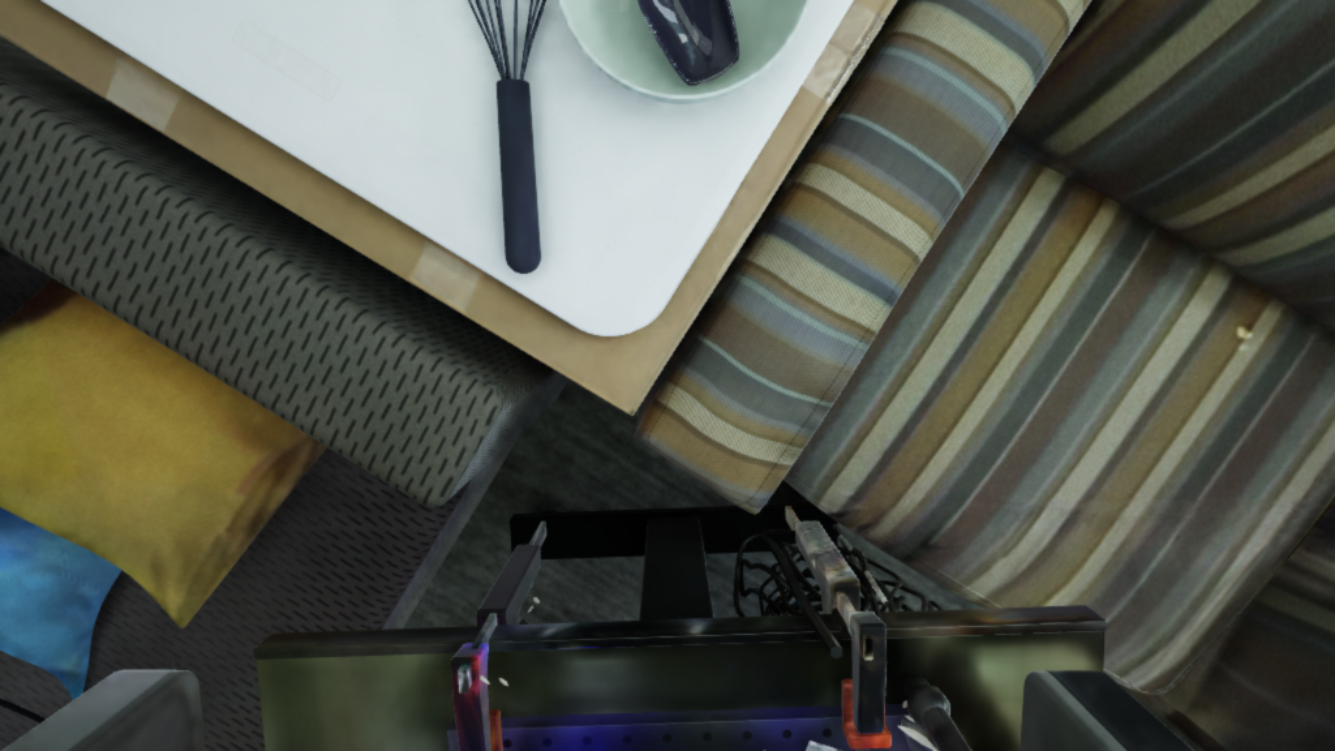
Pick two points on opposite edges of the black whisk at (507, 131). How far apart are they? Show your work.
Actual size ≈ 13.6 cm
Opposite edges: (507, 44), (507, 262)
Size in pixels = 262 - 44 = 218 px
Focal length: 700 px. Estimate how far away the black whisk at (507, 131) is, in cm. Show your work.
Depth = focal length * actual size / size in pixels = 700 * 13.6 / 218 = 43.7 cm
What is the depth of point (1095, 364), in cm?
73.2
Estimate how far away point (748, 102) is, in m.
0.473
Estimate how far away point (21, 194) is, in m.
0.531
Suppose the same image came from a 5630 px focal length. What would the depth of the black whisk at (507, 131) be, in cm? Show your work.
Depth = focal length * actual size / size in pixels = 5630 * 13.6 / 218 = 351.2 cm
